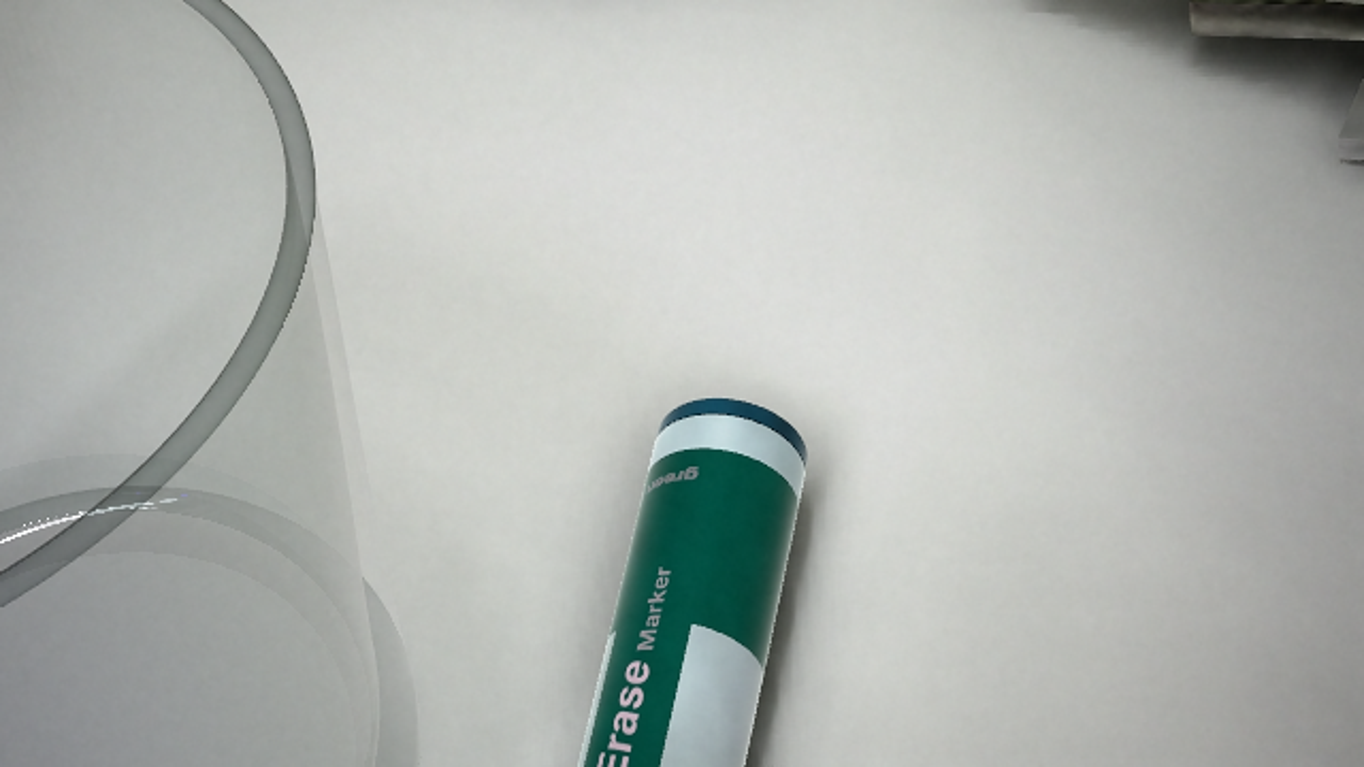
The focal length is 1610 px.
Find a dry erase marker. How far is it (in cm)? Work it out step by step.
Location: (721, 486)
Opposite edges: (622, 575), (777, 608)
Apparent size = sqrt((777 - 622)^2 + (608 - 575)^2) = 158 px
Real size: about 1.8 cm
Depth = focal length * real size / apparent size = 1610 * 1.8 / 158 = 18.3 cm
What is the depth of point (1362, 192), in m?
0.251
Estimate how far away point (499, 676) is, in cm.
19.5
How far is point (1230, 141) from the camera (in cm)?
25.9
